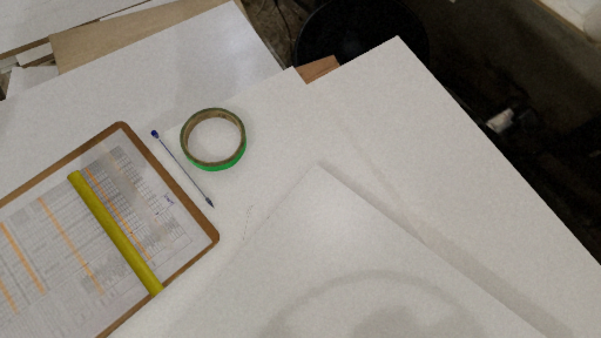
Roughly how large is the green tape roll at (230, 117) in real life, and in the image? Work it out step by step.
Real span ≈ 9.0 cm
Edges: (179, 139), (246, 139)
Span in the image = 246 - 179 = 67 px
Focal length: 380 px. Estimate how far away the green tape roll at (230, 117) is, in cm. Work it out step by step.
Distance from the camera = focal length · real span / span in the image = 380 · 9.0 / 67 = 51.0 cm
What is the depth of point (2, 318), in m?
0.445
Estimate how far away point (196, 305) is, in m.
0.449
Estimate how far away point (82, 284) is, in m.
0.463
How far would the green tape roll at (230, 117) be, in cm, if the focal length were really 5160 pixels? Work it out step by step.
Distance from the camera = focal length · real span / span in the image = 5160 · 9.0 / 67 = 693.1 cm
